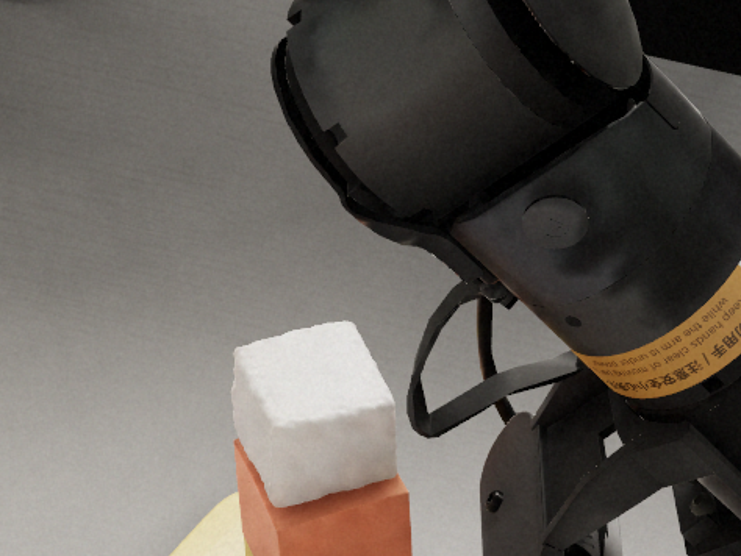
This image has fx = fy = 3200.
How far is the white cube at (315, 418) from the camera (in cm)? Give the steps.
Physical span ≈ 4.1 cm
Edge pixels: (290, 331), (337, 491)
Span in pixels = √((337 - 290)² + (491 - 331)²) = 167 px
Distance from the camera = focal length × physical span / span in pixels = 3200 × 4.1 / 167 = 78.6 cm
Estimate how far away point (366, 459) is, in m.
0.778
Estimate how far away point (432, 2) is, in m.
0.646
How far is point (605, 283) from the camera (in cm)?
68.2
